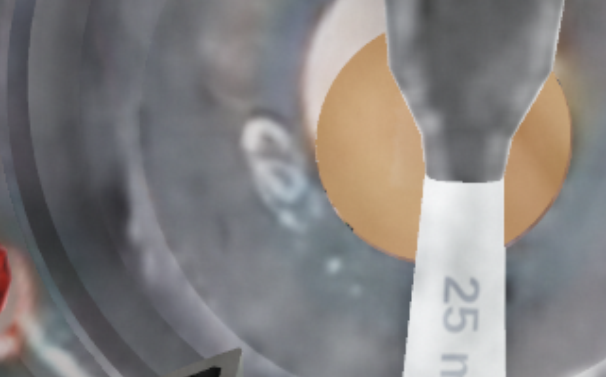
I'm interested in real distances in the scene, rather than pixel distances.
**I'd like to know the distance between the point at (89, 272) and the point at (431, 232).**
0.059 m

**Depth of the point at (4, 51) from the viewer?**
It's 0.125 m away.

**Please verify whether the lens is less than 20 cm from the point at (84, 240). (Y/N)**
Y

